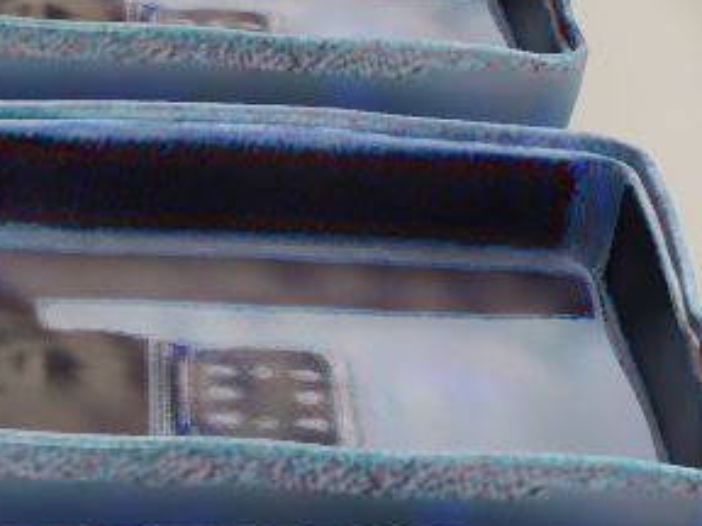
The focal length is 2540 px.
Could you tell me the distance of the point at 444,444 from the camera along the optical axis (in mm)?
244

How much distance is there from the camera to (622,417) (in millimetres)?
251

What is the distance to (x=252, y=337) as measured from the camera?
256 mm

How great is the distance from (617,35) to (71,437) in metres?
0.147

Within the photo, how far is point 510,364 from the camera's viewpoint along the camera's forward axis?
0.846ft

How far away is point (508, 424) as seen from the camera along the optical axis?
24.9 centimetres

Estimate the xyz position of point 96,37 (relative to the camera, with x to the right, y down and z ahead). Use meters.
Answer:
(-0.028, -0.025, 0.281)

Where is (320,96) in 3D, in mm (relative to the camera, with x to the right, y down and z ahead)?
(-3, -19, 288)

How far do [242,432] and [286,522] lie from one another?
0.086ft

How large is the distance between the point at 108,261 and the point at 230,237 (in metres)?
0.014

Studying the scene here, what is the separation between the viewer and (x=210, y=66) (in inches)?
11.21

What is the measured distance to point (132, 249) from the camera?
26.7cm

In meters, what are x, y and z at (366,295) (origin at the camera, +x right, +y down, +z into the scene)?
(0.002, 0.003, 0.264)

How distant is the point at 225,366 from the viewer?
25.1 cm

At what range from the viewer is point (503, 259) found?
0.893ft

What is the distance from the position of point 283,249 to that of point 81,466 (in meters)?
0.063
